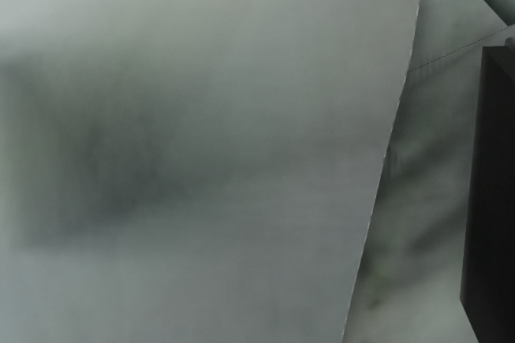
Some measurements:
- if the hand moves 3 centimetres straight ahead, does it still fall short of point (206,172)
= no
